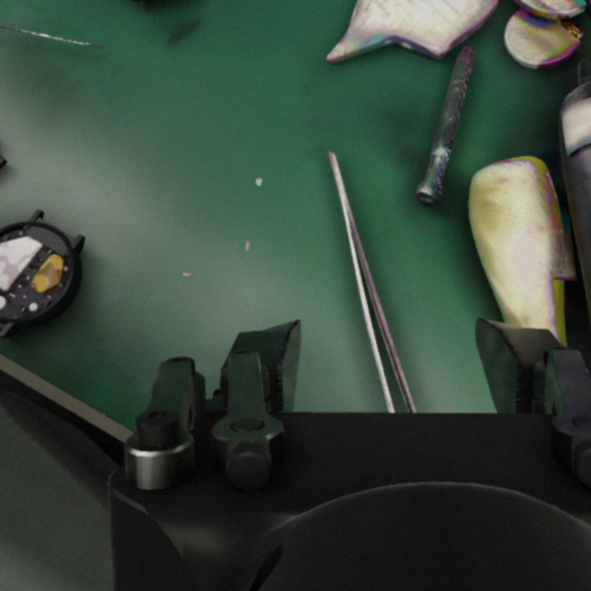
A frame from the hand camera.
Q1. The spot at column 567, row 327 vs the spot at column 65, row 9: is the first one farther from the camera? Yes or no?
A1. no

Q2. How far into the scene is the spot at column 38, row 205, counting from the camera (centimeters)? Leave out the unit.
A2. 32.8

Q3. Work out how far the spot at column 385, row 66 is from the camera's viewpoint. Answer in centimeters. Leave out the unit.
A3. 33.8

